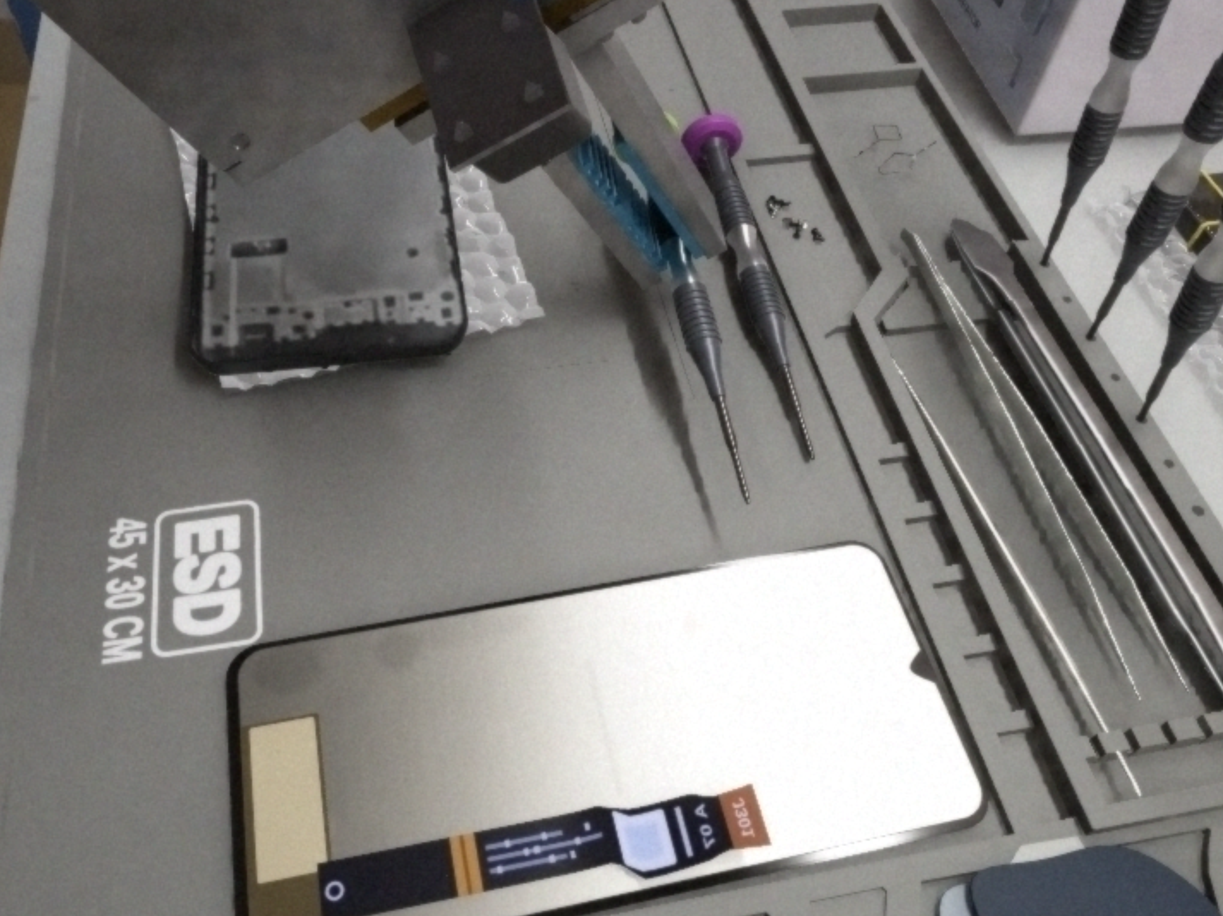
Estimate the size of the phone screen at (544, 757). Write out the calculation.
Actual span ≈ 15.9 cm
Edge pixels: (231, 820), (938, 678)
Span in the image = √((938 - 231)² + (820 - 678)²) = 721 px
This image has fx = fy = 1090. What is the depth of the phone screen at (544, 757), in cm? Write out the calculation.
Distance from the camera = focal length · actual span / span in the image = 1090 · 15.9 / 721 = 24.0 cm
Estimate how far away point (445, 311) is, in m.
0.304
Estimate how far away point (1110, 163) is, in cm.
37.2
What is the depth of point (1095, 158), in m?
0.291
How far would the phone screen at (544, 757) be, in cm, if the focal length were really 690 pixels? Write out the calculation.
Distance from the camera = focal length · actual span / span in the image = 690 · 15.9 / 721 = 15.2 cm
